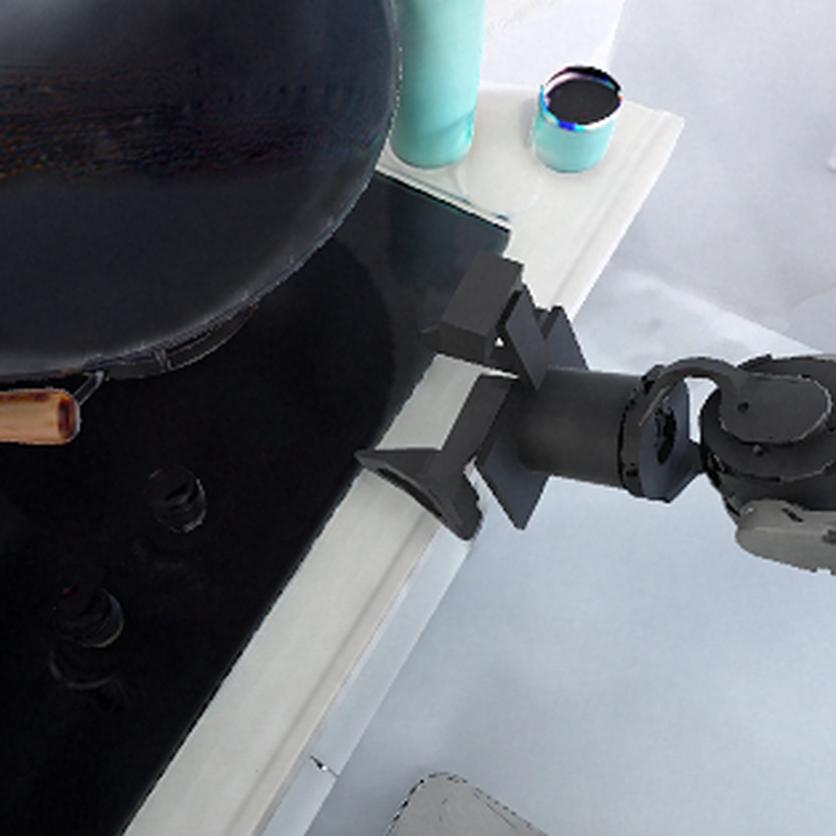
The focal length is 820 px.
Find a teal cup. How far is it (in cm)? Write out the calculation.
Pixel: (579, 123)
Opposite edges: (536, 106), (612, 131)
Size in the image = √((612 - 536)² + (131 - 106)²) = 80 px
Actual size ≈ 6.1 cm
Depth = focal length · actual size / size in the image = 820 · 6.1 / 80 = 62.5 cm
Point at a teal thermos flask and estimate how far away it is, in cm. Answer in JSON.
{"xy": [427, 131], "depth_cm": 63.5}
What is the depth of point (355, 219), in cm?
65.4
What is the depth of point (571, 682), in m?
1.395
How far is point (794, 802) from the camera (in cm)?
131.1
